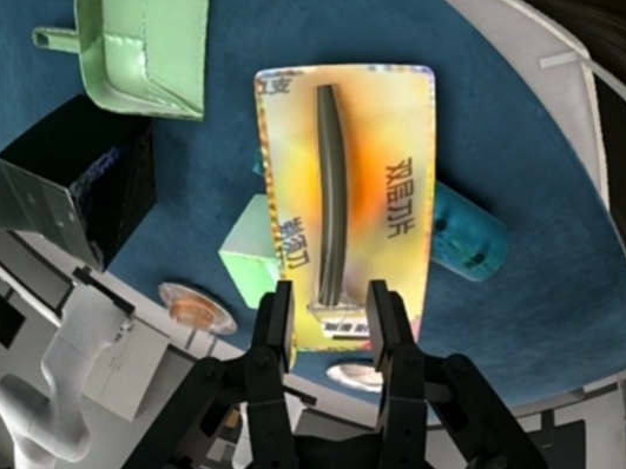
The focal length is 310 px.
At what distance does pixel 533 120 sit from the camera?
0.449 feet

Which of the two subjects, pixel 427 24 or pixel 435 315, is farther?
pixel 435 315

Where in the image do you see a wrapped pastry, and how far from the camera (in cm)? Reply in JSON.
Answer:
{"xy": [178, 315], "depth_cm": 40.8}

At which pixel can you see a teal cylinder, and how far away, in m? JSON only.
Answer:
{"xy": [476, 257], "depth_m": 0.172}

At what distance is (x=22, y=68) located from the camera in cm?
19.6

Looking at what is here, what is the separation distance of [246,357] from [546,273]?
265 millimetres

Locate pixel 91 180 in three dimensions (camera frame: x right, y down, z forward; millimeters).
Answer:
(-151, -36, 170)

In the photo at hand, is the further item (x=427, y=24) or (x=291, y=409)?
(x=291, y=409)

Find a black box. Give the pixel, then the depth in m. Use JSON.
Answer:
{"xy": [66, 195], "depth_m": 0.152}

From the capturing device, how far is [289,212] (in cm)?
16.9

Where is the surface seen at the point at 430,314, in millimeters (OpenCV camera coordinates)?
(127, 86, 310)

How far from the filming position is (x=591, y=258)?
193 millimetres

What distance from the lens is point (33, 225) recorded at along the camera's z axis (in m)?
0.209

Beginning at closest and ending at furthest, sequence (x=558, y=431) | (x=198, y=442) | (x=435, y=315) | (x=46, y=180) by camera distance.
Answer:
(x=198, y=442), (x=46, y=180), (x=435, y=315), (x=558, y=431)

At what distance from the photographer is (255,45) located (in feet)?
0.521

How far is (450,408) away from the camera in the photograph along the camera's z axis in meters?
0.098

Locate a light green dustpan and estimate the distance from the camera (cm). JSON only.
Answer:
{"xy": [160, 53], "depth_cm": 17.0}

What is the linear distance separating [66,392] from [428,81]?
0.751 meters

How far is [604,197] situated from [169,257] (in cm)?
129.1

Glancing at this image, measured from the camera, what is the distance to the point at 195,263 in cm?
36.2

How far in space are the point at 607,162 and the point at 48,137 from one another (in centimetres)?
114.2
